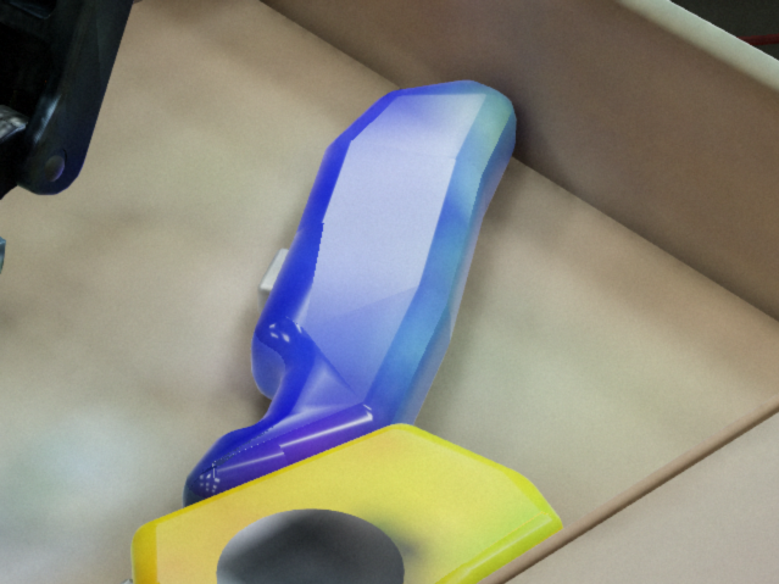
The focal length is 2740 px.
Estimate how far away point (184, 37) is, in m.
0.625
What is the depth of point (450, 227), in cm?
53.9
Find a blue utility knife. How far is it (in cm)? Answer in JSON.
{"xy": [407, 172], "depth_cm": 55.2}
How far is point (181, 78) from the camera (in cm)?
61.2
